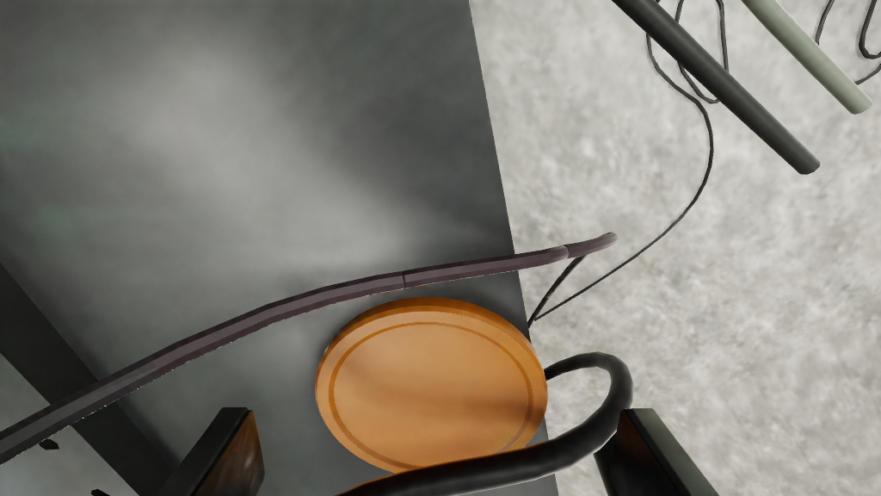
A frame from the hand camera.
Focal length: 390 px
- how far forward along the tool axis is the round orange lid relative to the finger tips
Tell me briefly.
- Looks like 0.5 cm.
- What move in the plane normal to the approach direction makes the tool tip face pixel (67, 260) head-on? Answer in a sentence.
- Correction is 10.0 cm to the left and 3.8 cm up.
- How far are the gripper fingertips from pixel (286, 454)? Tell me briefly.
- Approximately 6.8 cm.
- How far are you from pixel (409, 378)? Measure from the fingertips. Answer in a sentence.
- The gap is 1.1 cm.
- how much further does the gripper need to advance to be level with pixel (67, 260)
Tell me briefly.
- 1.0 cm more.
- Do I correct left or right to get aligned with the round orange lid? Tell me briefly.
- Left, that's it.
